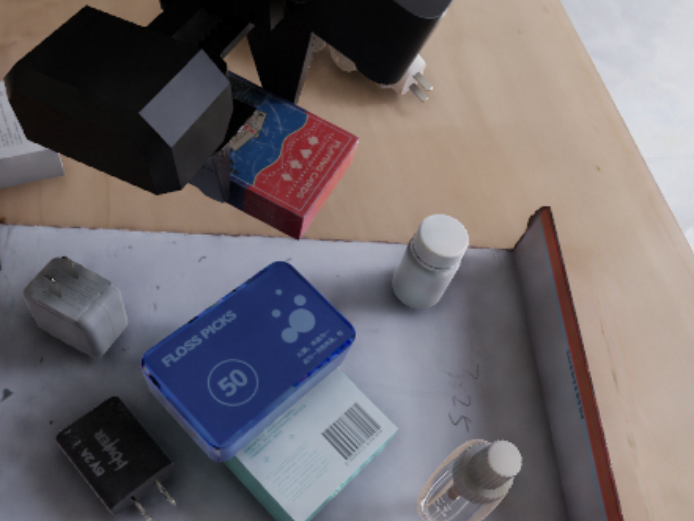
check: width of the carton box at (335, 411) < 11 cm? Yep
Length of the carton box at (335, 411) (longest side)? 7.3 cm
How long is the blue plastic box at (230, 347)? 9.2 cm
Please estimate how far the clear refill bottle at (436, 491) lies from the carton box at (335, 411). 6.3 cm
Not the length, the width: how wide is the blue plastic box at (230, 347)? 6.2 cm
